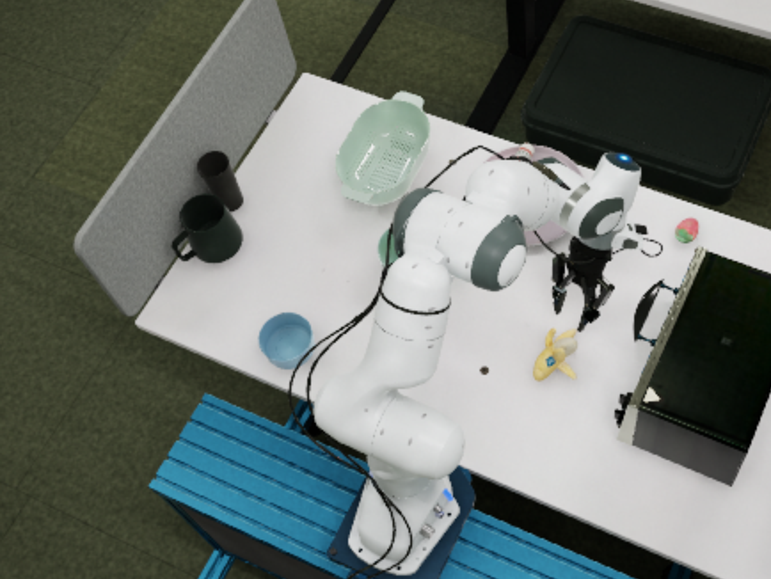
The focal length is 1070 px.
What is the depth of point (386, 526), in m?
1.882
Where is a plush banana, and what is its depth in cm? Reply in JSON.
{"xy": [556, 357], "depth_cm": 215.6}
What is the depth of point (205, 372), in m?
2.925
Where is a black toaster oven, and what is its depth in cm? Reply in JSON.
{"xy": [674, 404], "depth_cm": 193.1}
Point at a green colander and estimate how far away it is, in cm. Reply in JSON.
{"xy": [382, 125], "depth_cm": 250.4}
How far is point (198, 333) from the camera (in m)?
2.319
